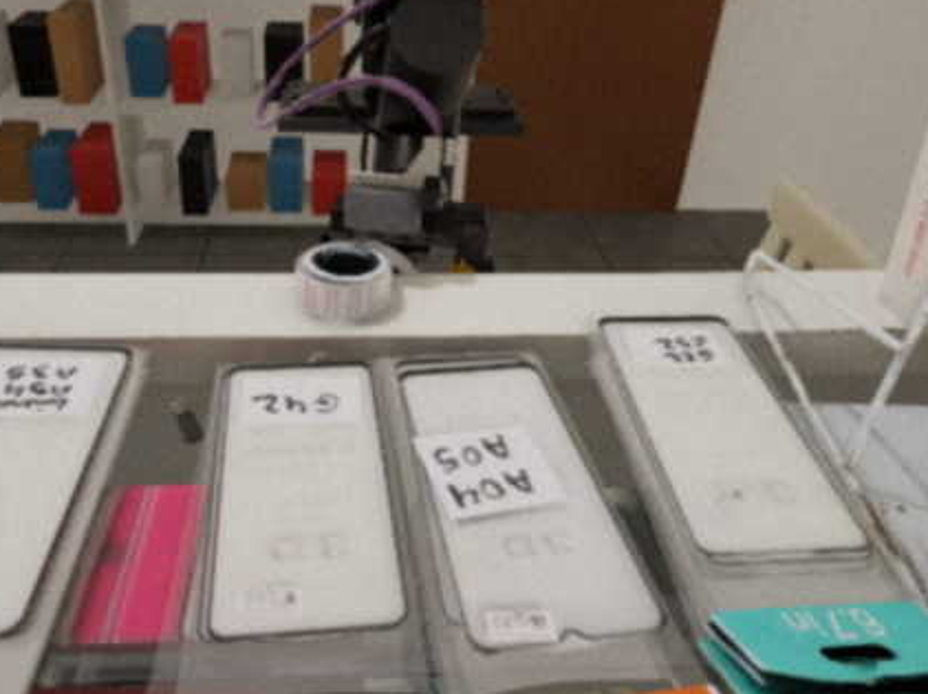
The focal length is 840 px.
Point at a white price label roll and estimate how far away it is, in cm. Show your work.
Location: (329, 278)
Opposite edges: (295, 278), (389, 278)
Apparent size = 389 - 295 = 94 px
True size ≈ 5.0 cm
Depth = focal length * true size / apparent size = 840 * 5.0 / 94 = 44.7 cm
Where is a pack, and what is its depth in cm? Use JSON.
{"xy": [503, 439], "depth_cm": 37.6}
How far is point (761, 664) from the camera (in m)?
0.273
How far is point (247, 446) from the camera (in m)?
0.367
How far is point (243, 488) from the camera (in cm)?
34.5
